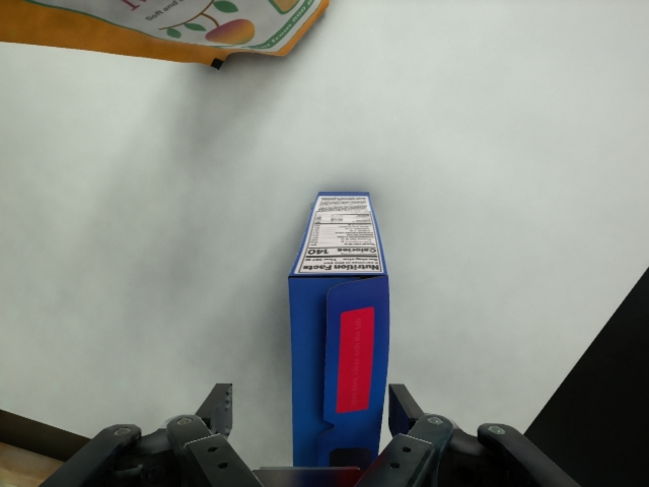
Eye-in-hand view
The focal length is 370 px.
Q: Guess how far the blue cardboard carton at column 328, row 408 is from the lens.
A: About 15.7 cm
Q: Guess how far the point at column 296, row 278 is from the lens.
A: About 14.2 cm
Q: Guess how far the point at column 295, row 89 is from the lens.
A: About 25.2 cm
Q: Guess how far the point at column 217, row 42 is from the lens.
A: About 18.7 cm
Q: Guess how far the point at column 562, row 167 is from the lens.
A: About 25.6 cm
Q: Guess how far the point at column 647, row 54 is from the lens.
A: About 22.9 cm
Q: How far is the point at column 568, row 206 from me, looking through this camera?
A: About 26.5 cm
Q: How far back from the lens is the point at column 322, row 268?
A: About 14.5 cm
